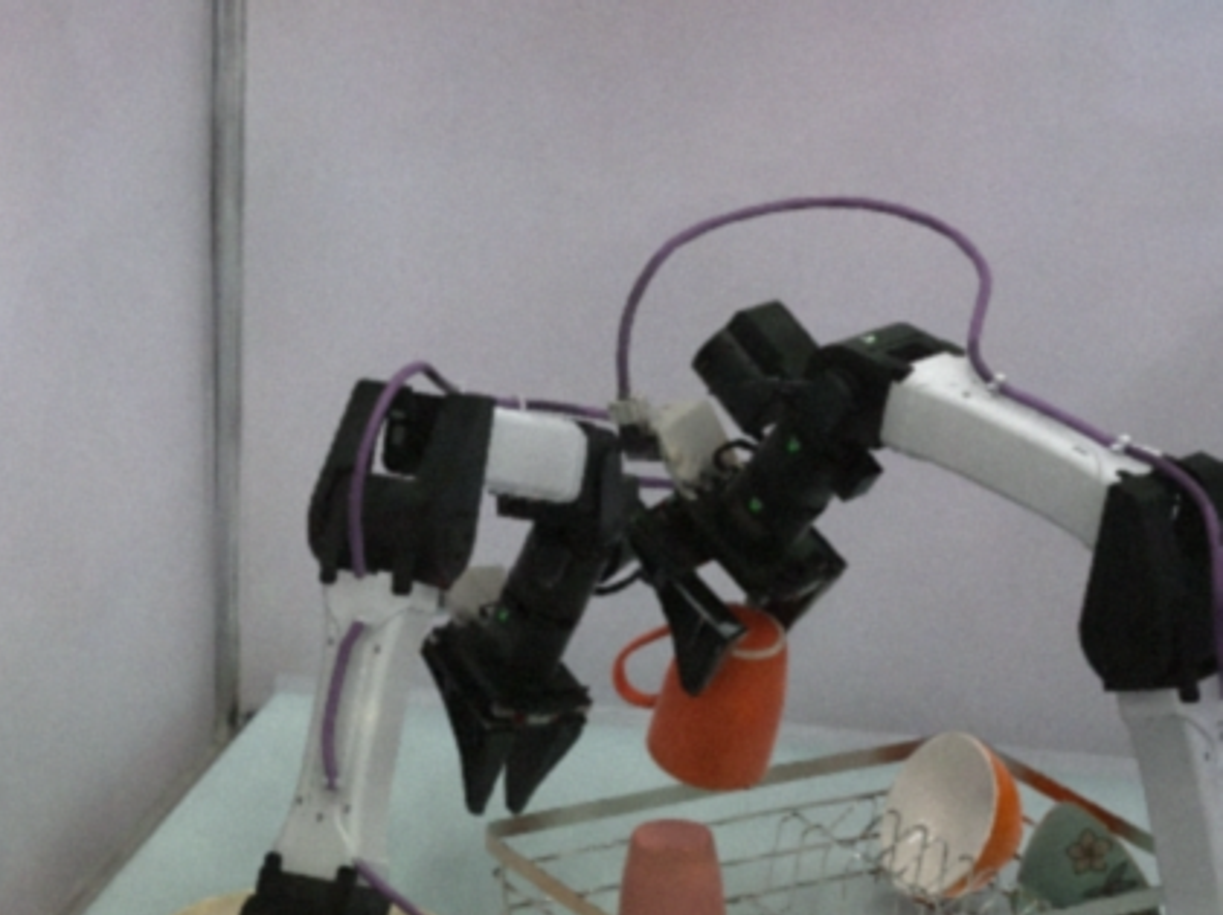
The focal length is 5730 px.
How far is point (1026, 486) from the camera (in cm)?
347.4
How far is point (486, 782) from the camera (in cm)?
394.0
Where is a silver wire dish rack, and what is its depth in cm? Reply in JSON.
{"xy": [1119, 904], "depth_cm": 376.4}
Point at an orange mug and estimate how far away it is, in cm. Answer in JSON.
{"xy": [692, 750], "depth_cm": 372.2}
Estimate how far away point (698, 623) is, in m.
3.675
